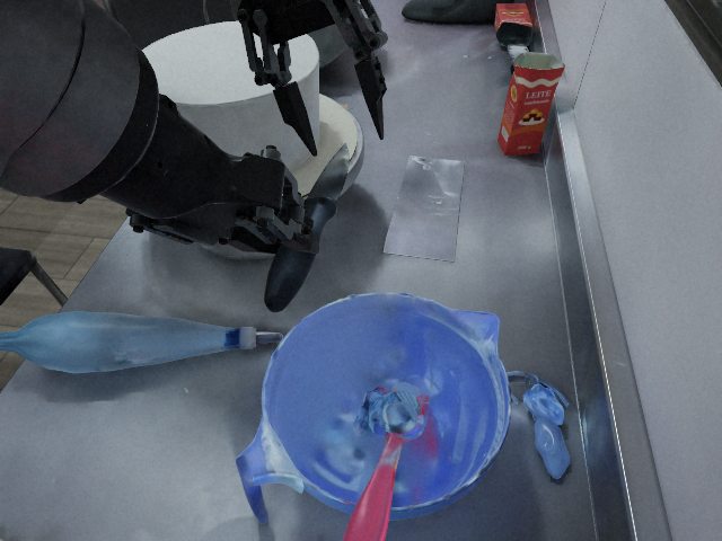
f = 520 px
1. Give the true size of the upright red carton at [531, 121] along its longest axis. [cm]
14.4
2. What's the minimum gripper opening that fits around the upright red carton at [531, 121]? [cm]
6.5
3. What distance separates the upright red carton at [531, 121] from the pink spatula at [392, 413]? [cm]
51.8
4. Guess how far the light blue piping bag at [77, 340] is from the lens. [cm]
50.1
